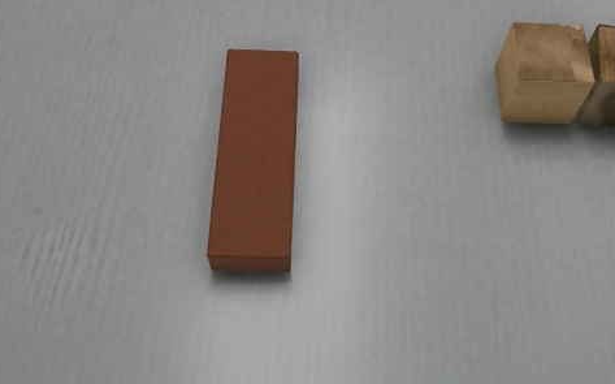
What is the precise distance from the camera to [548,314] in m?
0.249

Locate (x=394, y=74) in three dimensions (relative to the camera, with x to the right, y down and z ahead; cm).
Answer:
(3.7, -5.0, 29.7)

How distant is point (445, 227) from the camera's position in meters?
0.264

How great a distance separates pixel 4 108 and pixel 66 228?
6.2 cm

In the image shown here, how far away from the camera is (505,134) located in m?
0.284

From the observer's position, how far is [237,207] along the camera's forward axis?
250mm

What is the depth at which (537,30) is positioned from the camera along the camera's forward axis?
271 mm

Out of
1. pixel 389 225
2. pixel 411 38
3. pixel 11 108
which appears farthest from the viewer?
pixel 411 38

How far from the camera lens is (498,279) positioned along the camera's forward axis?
0.255 m

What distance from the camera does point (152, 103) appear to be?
0.288m

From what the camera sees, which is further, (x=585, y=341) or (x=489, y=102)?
(x=489, y=102)

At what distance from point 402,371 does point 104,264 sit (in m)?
0.113

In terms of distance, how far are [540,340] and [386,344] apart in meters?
0.055

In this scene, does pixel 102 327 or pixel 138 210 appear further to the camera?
pixel 138 210

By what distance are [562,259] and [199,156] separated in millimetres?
144

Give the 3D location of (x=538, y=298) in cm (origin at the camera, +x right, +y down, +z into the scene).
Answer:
(8.4, 3.9, 25.2)

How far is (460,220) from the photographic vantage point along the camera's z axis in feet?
0.872
